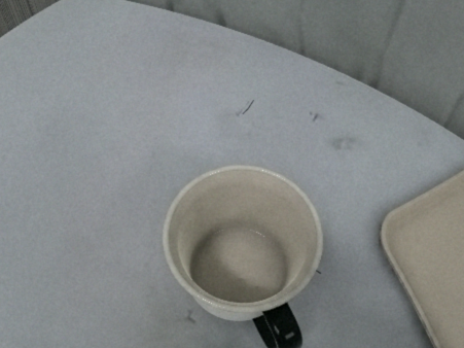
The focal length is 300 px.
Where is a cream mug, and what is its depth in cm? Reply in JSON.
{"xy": [269, 248], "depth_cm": 21.1}
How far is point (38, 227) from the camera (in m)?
0.219
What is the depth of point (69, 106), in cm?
29.8
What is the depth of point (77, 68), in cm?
33.7
